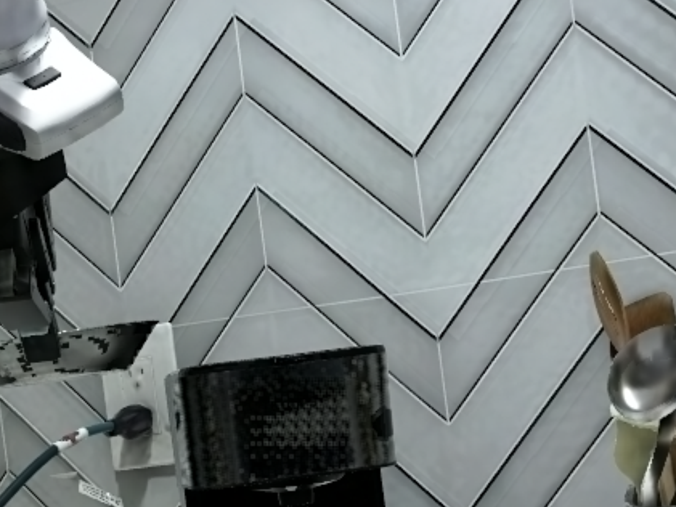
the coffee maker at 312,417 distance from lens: 1.17 m.
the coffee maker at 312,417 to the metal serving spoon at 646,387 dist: 0.25 m.
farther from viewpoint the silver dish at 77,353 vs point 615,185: Point 615,185.
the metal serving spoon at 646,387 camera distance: 1.02 m.
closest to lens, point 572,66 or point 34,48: Point 34,48.
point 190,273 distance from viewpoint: 1.54 m.
